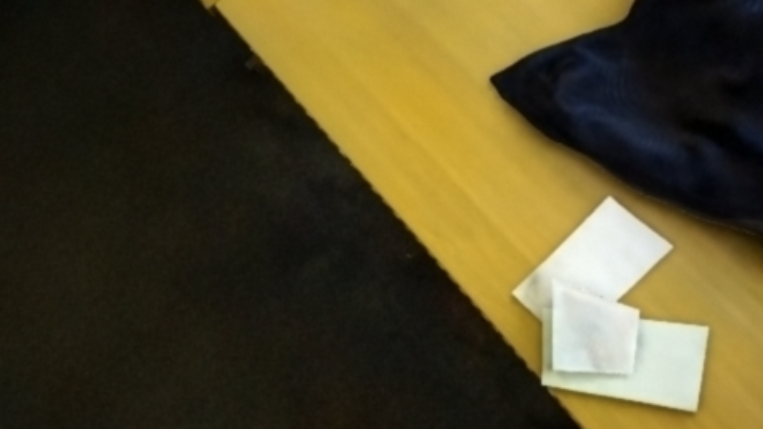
> teleop here, will the paper towel at <612, 333> fit between the pads at 4 cm open?
no
